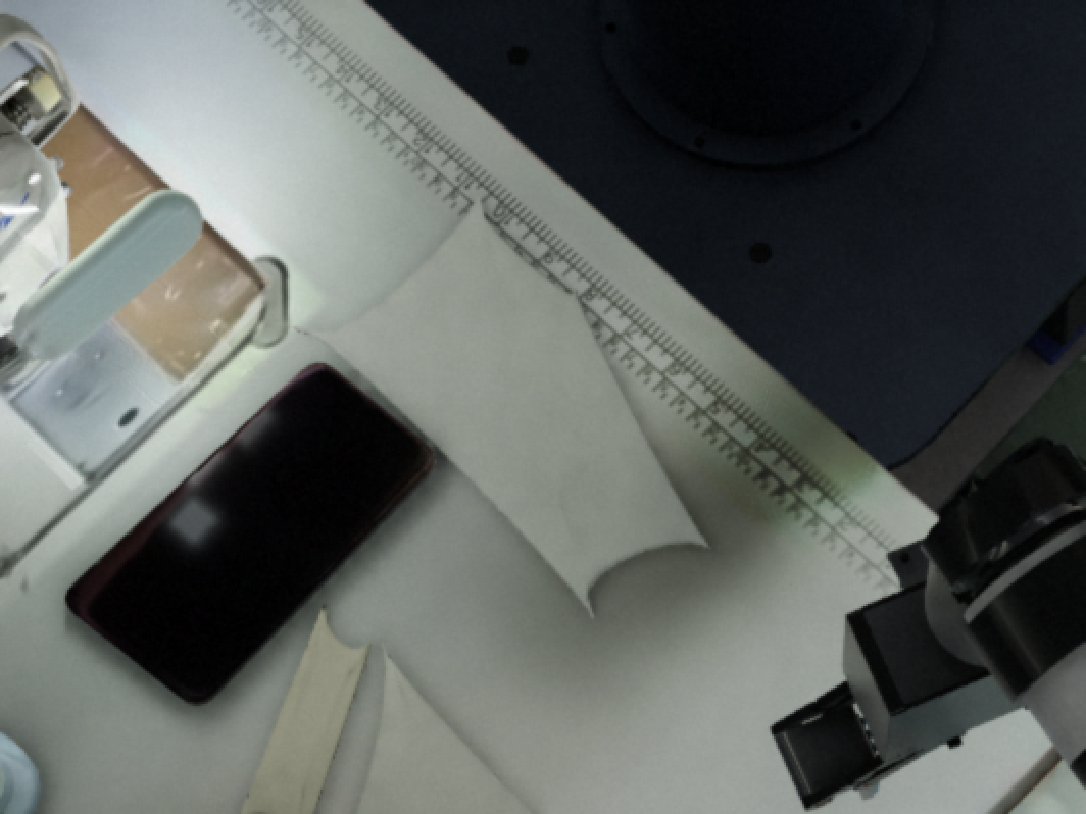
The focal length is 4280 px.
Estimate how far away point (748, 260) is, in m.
2.413
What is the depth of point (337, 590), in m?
1.838
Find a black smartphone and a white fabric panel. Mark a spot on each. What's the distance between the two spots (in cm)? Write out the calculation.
Black smartphone: at (243, 588), depth ≈ 183.2 cm
White fabric panel: at (537, 358), depth ≈ 186.0 cm
Gap across the image ≈ 16.1 cm
Depth gap = 186.0 − 183.2 = 2.8 cm
Total distance = √(gap across the image² + depth gap²) = √(16.1² + 2.8²) = 16.3 cm
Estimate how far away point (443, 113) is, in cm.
190.7
